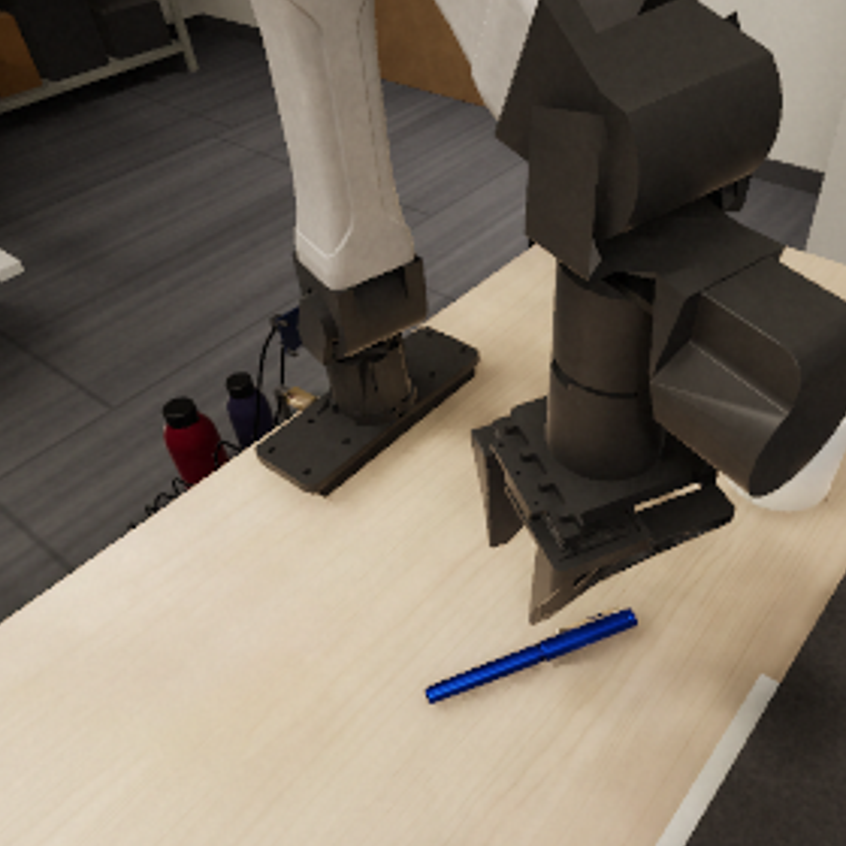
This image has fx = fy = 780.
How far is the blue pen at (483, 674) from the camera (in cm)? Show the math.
Real span ~ 7.5 cm
Edge pixels: (426, 697), (543, 651)
Span in pixels = sqrt((543 - 426)**2 + (697 - 651)**2) = 126 px
Distance = focal length * real span / span in pixels = 780 * 7.5 / 126 = 46.4 cm
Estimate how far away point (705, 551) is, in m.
0.543
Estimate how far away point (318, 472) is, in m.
0.576
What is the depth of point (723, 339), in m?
0.257
